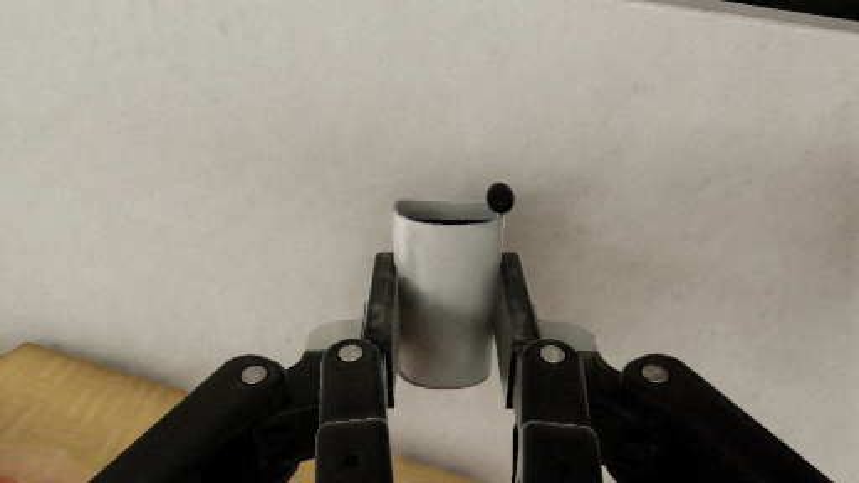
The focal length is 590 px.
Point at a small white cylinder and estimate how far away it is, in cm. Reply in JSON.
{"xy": [458, 317], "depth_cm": 15.1}
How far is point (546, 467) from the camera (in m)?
0.090
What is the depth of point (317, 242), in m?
0.194
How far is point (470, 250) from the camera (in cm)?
14.1
